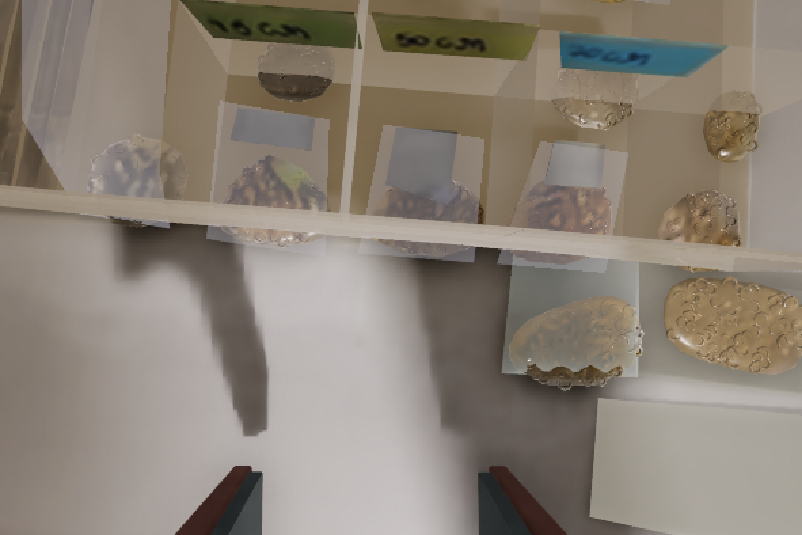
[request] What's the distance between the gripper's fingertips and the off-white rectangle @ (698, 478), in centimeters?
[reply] It's 9.9 cm.
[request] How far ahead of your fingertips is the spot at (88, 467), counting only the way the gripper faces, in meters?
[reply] Around 0.022 m forward.
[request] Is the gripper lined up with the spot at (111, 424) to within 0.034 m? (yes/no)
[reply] No.
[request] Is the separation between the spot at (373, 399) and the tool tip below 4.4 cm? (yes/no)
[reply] Yes.
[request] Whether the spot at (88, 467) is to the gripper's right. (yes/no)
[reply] No.
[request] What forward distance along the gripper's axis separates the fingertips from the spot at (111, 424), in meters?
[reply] That'd be 0.022 m.
